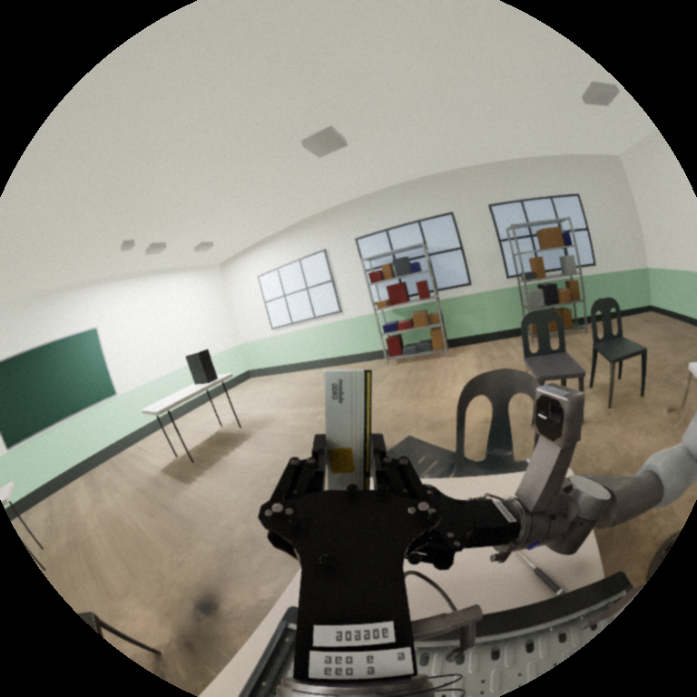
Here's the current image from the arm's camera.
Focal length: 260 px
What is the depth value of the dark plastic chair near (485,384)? ~39.1 inches
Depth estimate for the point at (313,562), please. ~3.3 inches
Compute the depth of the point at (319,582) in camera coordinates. ~2.9 inches
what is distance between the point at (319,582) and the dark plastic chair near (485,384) ~43.0 inches
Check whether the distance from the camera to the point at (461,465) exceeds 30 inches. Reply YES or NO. YES
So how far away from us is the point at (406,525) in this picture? ~4.0 inches
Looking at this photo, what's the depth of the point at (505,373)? ~36.9 inches
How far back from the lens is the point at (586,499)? ~6.2 inches
